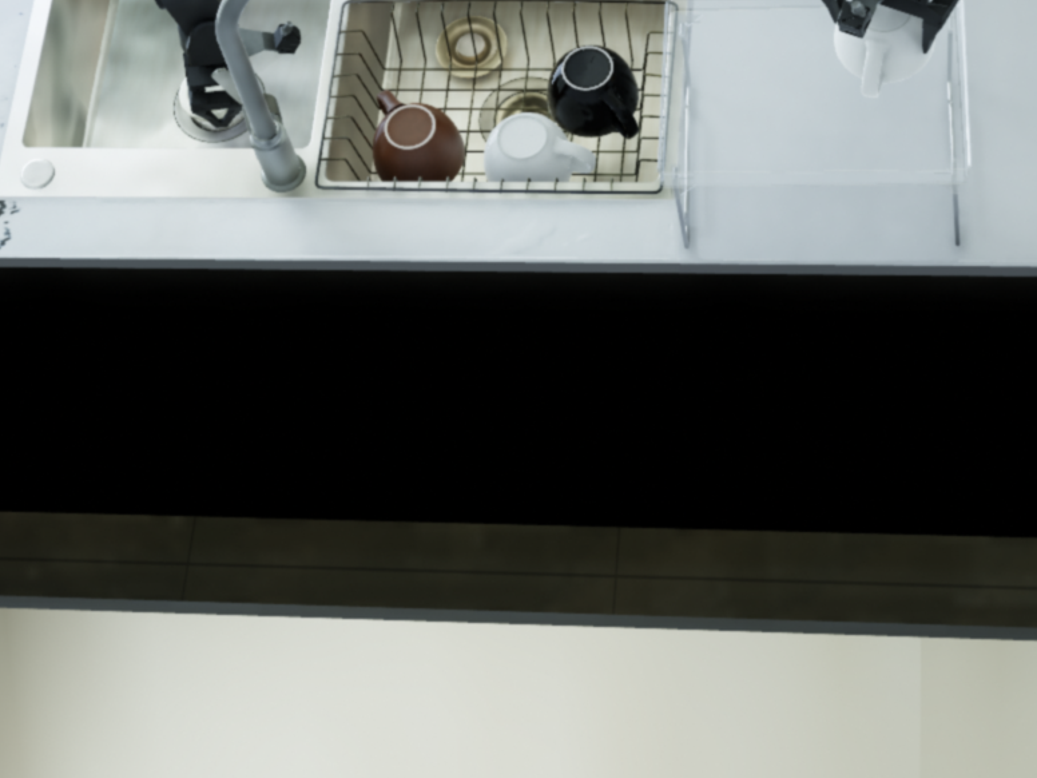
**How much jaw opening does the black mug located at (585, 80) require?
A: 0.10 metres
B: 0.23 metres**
A

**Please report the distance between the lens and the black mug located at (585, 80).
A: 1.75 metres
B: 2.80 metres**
B

